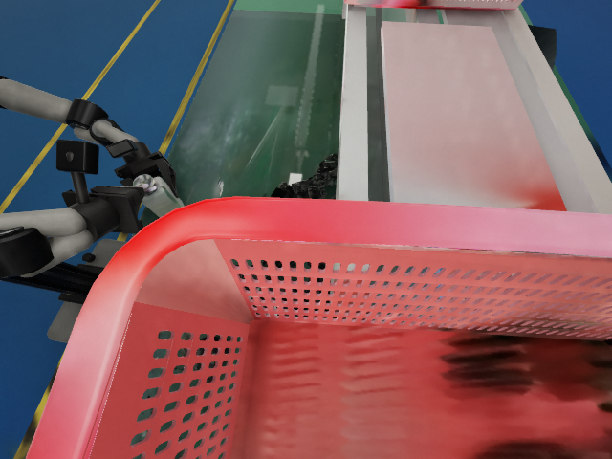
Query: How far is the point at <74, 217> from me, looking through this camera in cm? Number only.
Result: 31.5
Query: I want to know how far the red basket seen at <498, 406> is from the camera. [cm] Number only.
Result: 17.8
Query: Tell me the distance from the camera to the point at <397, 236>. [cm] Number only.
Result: 10.8
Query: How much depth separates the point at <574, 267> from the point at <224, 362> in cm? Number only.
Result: 32.6
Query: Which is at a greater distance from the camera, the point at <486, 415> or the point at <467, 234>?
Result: point at <486, 415>
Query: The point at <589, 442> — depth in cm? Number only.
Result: 17.0
